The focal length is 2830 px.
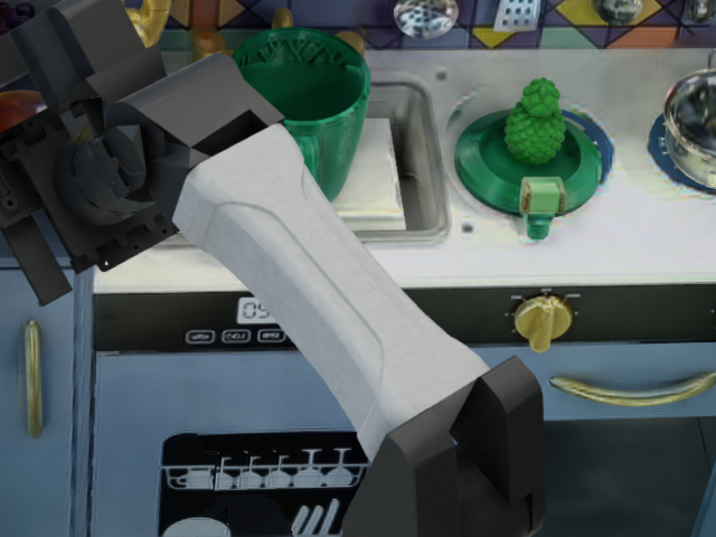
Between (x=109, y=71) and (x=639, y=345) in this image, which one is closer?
(x=109, y=71)

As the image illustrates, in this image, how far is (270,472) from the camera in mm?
2044

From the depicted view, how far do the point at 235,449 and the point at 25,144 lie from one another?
0.438 m

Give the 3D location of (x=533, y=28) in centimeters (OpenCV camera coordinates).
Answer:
(12.6, -17.3, 204.3)

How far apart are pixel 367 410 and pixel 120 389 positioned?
54.4 centimetres

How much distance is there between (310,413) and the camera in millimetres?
2000

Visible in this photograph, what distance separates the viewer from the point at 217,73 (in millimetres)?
1510

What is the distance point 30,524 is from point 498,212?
416mm

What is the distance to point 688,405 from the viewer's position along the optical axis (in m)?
2.037

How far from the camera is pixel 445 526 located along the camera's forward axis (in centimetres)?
144.2

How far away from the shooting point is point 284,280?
1.462 meters

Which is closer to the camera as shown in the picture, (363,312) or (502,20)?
(363,312)

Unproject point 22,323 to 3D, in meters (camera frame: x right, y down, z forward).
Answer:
(-0.225, 0.037, 1.901)

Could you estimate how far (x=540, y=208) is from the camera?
6.354 feet

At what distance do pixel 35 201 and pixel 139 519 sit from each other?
46.3 centimetres

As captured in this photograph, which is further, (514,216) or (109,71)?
(514,216)

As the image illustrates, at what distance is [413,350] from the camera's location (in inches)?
56.75

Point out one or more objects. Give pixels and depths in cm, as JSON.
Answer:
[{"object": "silver pot lid", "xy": [713, 115], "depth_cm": 198.6}, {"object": "stove knob", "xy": [539, 318], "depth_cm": 193.1}, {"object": "green pineapple", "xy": [535, 139], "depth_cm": 195.8}]
